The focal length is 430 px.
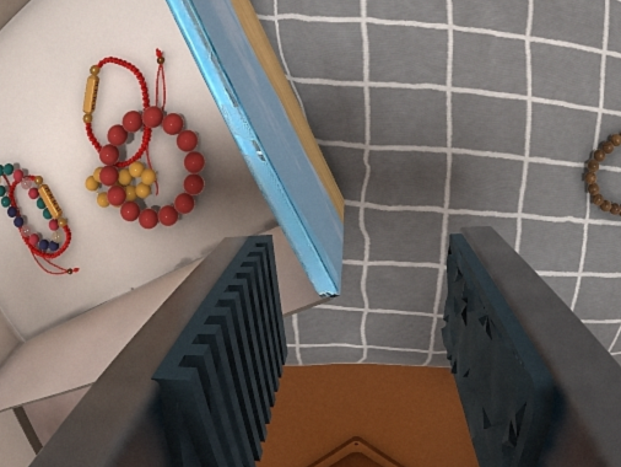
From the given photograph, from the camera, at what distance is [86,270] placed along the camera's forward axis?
1.002 ft

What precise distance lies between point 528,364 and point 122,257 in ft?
1.006

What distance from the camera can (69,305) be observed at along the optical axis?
0.322m

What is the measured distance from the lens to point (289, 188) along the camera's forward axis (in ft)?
0.493

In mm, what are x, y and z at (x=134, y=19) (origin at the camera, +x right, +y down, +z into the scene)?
(-111, -131, 230)

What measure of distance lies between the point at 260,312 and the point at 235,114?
8.7cm

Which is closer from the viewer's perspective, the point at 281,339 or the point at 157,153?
the point at 281,339

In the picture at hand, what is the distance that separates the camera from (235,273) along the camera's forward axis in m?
0.059

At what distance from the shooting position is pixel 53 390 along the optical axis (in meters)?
0.210

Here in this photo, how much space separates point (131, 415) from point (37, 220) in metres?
0.328

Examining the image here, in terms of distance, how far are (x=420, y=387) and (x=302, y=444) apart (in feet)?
0.762

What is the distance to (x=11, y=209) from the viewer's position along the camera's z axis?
0.279m

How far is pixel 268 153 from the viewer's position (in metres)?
0.143

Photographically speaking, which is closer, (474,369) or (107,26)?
(474,369)

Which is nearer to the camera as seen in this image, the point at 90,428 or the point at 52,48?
the point at 90,428

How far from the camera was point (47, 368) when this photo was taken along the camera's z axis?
0.828ft

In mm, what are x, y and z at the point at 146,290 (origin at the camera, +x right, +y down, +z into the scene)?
(-116, 39, 289)
